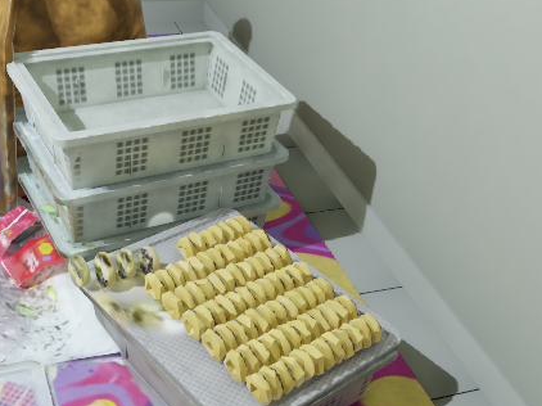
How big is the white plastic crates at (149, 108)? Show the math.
True span ≈ 67.7 cm
Edges: (30, 123), (291, 92)
Span in the image = sqrt((291 - 30)^2 + (123 - 92)^2) = 263 px
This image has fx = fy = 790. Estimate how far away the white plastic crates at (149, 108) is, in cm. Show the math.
Depth = focal length * true span / span in the image = 790 * 67.7 / 263 = 203.4 cm
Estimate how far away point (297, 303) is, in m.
1.77
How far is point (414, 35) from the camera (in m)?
2.03
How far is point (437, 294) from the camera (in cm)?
206.6
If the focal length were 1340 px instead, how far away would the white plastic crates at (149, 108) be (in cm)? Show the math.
Depth = focal length * true span / span in the image = 1340 * 67.7 / 263 = 344.9 cm
